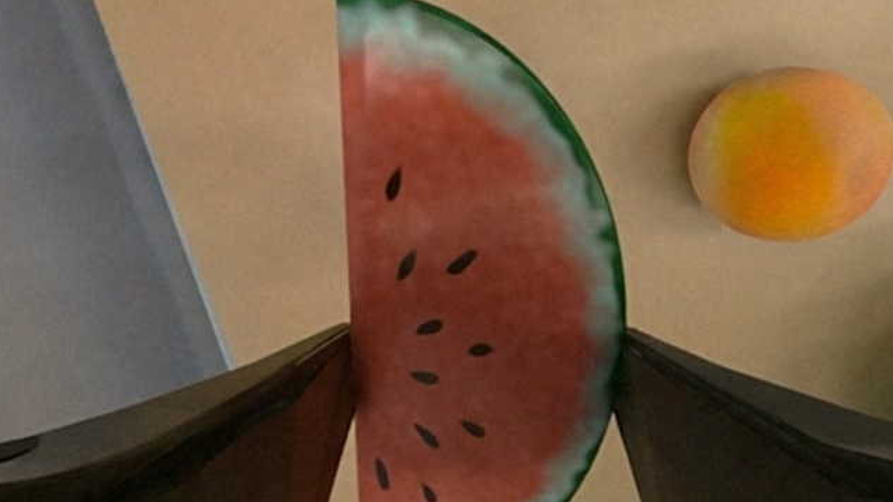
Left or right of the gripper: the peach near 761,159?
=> right
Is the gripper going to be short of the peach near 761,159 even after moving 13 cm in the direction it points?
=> no
